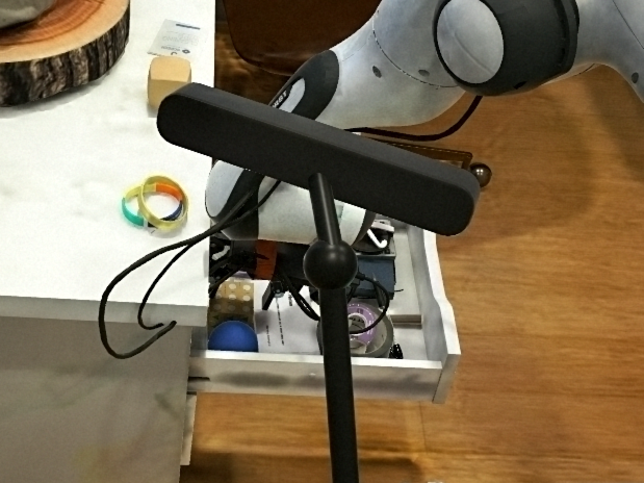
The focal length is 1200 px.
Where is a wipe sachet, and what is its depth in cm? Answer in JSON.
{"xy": [187, 41], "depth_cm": 159.1}
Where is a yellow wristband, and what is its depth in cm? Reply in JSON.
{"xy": [140, 203], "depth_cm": 133.5}
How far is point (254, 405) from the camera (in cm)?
211.7
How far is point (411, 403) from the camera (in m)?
2.150
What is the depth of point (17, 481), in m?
1.612
